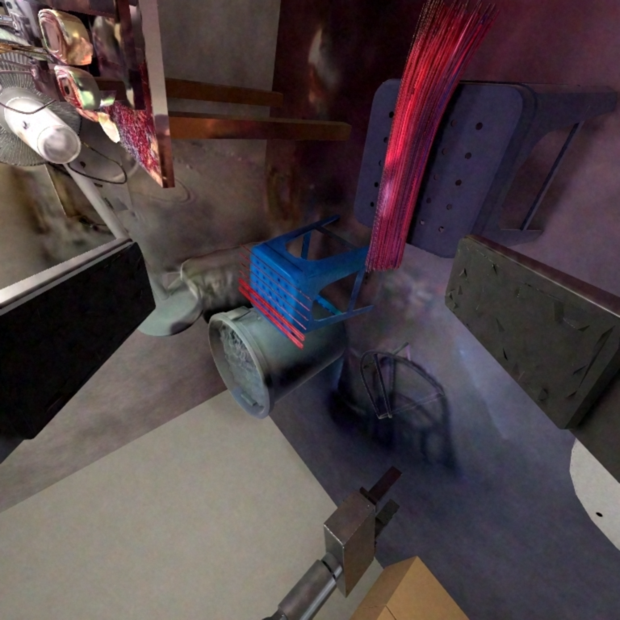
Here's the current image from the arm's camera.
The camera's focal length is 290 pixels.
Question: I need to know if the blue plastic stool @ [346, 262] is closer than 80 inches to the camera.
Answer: yes

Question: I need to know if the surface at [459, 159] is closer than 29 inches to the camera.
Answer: yes

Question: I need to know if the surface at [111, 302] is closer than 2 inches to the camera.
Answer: no

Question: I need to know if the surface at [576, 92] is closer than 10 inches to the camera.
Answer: no

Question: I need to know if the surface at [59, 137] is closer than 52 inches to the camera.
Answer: yes

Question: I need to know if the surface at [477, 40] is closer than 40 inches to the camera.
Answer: yes

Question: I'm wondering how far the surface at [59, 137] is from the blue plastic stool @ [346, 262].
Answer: 33.8 inches

